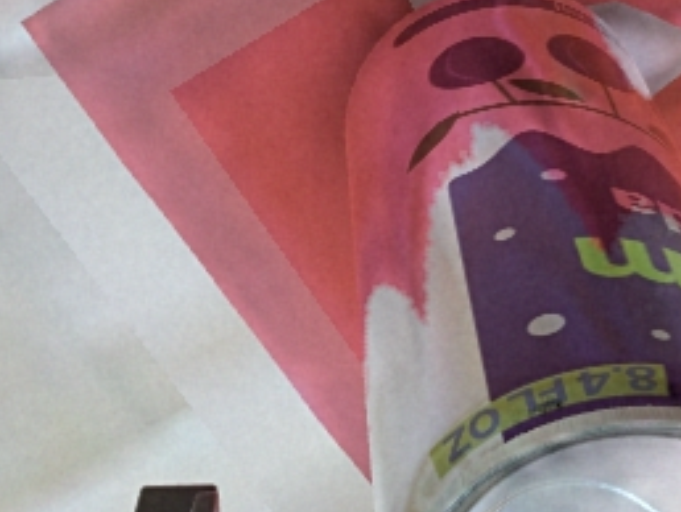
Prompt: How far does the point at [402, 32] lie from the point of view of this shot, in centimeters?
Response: 28.0 centimeters.

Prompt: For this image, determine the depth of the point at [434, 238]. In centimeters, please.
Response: Approximately 21.6 centimeters.

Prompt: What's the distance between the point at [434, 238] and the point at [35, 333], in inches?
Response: The distance is about 5.1 inches.

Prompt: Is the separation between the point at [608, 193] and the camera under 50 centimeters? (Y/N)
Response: Y

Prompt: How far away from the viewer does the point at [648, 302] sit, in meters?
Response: About 0.188 meters from the camera.

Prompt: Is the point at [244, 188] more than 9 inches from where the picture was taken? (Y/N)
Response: Y

